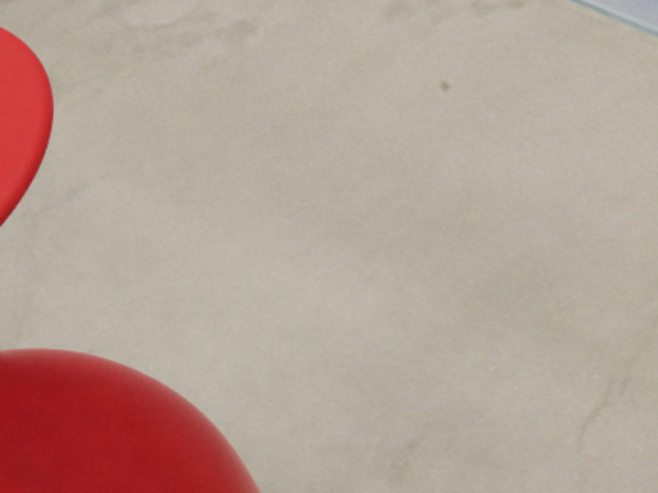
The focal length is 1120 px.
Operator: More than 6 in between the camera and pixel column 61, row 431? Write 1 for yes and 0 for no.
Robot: 1
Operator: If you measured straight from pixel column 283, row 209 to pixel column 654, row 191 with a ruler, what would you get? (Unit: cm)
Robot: 18 cm.
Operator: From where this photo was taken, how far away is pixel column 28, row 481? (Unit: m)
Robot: 0.21 m.
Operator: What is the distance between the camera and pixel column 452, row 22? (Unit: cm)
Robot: 60 cm.
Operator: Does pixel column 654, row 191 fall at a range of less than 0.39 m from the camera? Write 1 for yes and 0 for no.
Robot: 0
